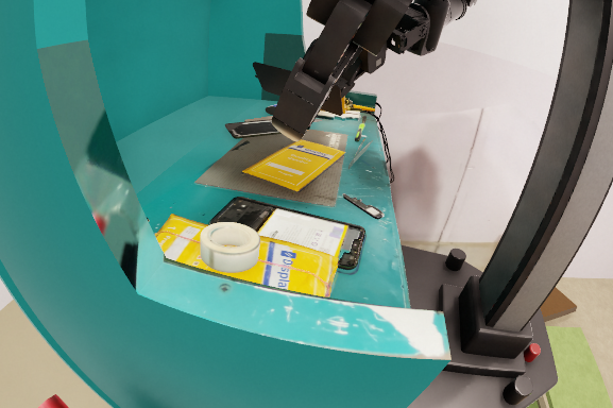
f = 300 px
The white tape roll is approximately 46 mm in width.
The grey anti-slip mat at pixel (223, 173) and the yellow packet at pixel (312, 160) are 142 mm apart.
